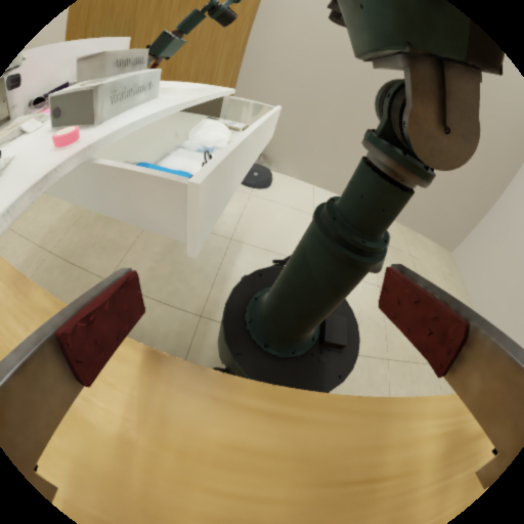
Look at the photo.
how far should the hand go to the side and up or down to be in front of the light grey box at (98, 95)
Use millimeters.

Left 267mm / up 225mm

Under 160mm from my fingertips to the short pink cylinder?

No

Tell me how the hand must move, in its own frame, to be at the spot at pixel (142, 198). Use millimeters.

Left 165mm / up 31mm / forward 228mm

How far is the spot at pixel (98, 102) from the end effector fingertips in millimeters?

422mm

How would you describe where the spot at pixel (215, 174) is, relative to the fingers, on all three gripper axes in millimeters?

Left 58mm / up 56mm / forward 241mm

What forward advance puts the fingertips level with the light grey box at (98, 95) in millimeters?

238mm

